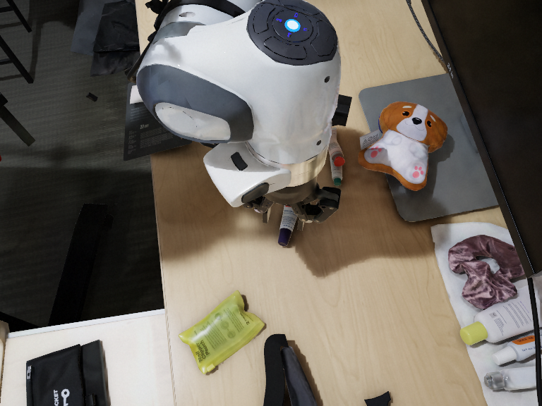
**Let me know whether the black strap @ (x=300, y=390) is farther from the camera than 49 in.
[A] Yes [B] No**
[B] No

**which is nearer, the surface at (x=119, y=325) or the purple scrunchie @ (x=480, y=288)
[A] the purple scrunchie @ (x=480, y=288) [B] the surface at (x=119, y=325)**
[A] the purple scrunchie @ (x=480, y=288)

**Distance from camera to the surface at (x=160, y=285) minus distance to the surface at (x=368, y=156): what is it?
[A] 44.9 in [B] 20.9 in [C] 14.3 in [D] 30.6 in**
[D] 30.6 in

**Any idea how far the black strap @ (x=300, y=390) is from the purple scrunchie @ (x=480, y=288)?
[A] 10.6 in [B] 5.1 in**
[A] 10.6 in

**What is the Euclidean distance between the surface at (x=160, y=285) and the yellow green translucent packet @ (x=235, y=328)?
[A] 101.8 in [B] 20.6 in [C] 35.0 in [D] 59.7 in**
[C] 35.0 in

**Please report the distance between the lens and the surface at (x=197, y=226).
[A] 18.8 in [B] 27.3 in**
[B] 27.3 in

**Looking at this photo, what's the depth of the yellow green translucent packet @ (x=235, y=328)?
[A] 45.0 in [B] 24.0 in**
[B] 24.0 in

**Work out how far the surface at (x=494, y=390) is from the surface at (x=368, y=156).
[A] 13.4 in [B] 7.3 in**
[A] 13.4 in

